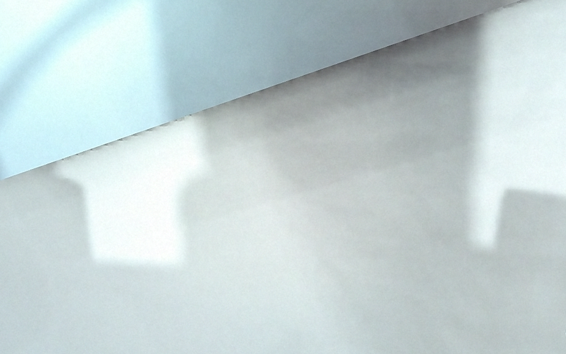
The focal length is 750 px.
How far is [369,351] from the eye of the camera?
16.8 cm

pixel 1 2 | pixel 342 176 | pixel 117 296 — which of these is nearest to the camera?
pixel 1 2

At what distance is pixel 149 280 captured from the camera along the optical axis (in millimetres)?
170

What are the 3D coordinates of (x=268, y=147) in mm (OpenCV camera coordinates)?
(-3, -6, 151)

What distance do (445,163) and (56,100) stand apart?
0.073 meters

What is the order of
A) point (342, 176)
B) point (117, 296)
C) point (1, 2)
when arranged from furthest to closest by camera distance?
point (117, 296)
point (342, 176)
point (1, 2)

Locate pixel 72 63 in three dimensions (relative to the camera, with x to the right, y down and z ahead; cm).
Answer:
(-3.5, -1.9, 12.5)

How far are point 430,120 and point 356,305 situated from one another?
0.149 feet

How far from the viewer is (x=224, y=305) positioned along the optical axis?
0.169 metres

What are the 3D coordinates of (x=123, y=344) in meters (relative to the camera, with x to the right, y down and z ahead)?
(-0.038, 0.040, 0.179)

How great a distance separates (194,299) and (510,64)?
0.278 feet

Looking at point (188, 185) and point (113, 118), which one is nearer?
point (113, 118)

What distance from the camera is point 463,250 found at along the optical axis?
0.153 meters

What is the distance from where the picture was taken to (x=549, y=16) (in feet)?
0.431

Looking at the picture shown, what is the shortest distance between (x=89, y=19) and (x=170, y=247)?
60 mm

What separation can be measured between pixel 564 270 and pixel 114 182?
95mm

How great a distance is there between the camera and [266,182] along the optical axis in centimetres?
15.4

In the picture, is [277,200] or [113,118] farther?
[277,200]

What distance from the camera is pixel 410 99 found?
0.142 metres

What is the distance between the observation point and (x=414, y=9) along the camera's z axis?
11.2 cm

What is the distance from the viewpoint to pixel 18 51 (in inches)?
4.96

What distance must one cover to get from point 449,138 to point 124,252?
75 millimetres

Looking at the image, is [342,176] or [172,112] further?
[342,176]
